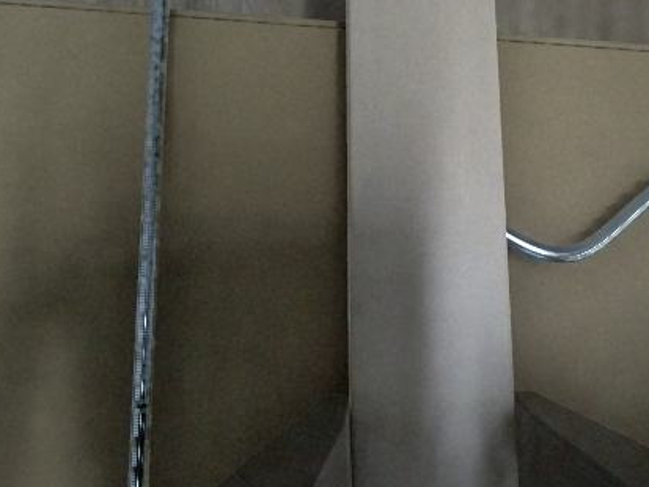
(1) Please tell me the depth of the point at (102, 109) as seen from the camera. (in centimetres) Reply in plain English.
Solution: The point at (102, 109) appears at a camera distance of 12.5 centimetres.
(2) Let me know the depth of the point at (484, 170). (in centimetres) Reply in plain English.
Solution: The image puts the point at (484, 170) at a depth of 10.4 centimetres.
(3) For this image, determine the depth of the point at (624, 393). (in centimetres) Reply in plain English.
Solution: The camera sees the point at (624, 393) at a depth of 10.8 centimetres.
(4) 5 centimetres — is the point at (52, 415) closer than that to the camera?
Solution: No.
